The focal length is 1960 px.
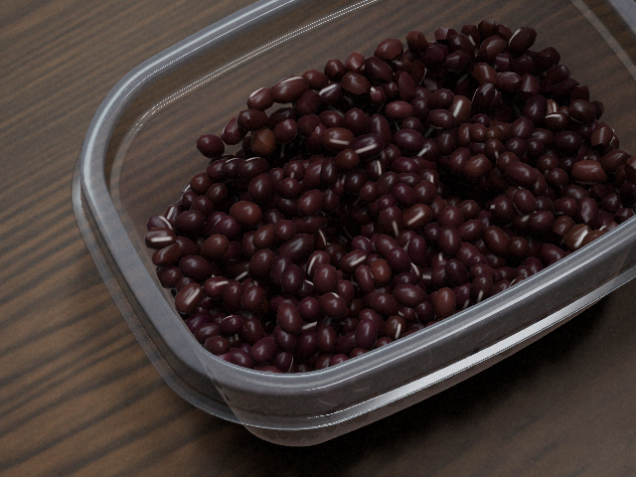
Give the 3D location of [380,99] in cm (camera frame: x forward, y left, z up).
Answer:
(55.4, -1.8, 3.9)

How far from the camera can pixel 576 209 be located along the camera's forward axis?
54.4cm

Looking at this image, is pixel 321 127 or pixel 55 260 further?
pixel 55 260

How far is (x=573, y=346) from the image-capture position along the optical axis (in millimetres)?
566

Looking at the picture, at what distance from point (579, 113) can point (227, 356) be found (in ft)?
0.397

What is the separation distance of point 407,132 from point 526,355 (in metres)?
0.074

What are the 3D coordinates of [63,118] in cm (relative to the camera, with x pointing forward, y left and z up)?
(61.3, 8.0, 3.7)

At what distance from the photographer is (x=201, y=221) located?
1.787 feet

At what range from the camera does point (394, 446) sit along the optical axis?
553 millimetres

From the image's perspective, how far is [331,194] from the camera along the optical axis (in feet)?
1.795

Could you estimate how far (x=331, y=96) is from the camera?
0.553 m

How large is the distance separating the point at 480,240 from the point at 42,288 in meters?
0.135

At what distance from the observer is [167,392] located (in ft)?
1.853

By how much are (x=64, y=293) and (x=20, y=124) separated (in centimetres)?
6.3

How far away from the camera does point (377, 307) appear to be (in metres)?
0.530

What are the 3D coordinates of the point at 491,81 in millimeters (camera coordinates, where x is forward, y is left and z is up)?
(558, -49, 45)

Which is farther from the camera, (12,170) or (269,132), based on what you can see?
(12,170)

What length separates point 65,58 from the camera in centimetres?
62.4

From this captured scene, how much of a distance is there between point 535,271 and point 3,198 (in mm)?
171

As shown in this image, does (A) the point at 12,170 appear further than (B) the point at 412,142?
Yes

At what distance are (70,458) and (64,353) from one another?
34 millimetres
